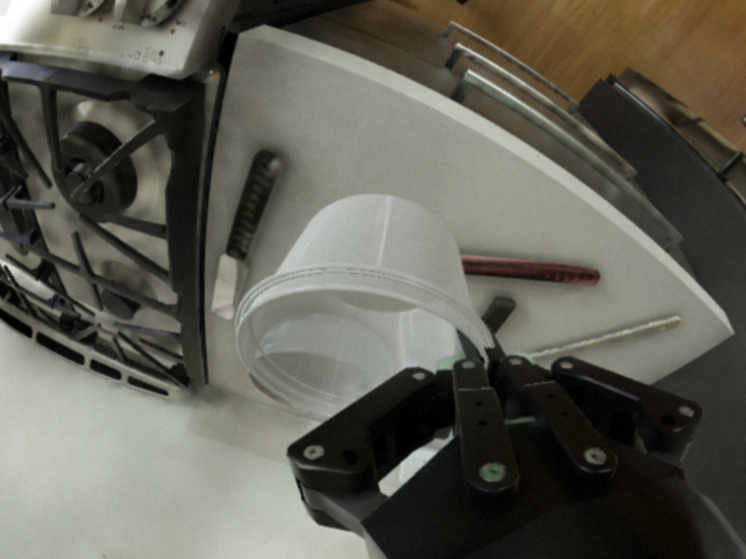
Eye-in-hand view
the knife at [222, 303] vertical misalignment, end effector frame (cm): down: 5.3
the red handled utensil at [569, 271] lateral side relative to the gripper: right
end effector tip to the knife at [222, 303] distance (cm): 33.9
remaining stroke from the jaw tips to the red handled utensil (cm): 14.2
